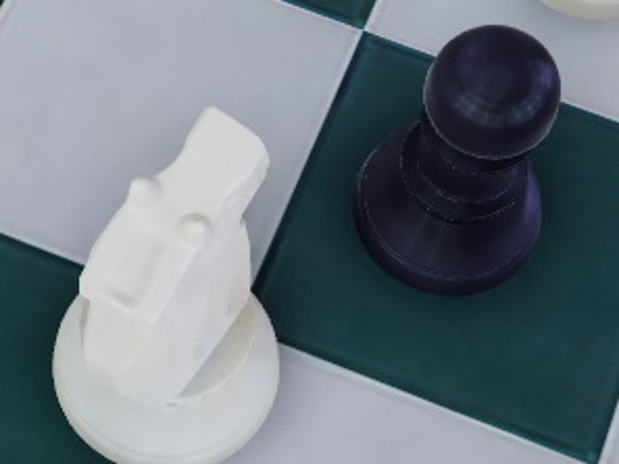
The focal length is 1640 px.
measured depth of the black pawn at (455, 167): 15.7 cm
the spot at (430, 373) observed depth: 16.9 cm
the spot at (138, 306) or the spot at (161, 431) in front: the spot at (138, 306)
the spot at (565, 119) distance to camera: 18.3 cm
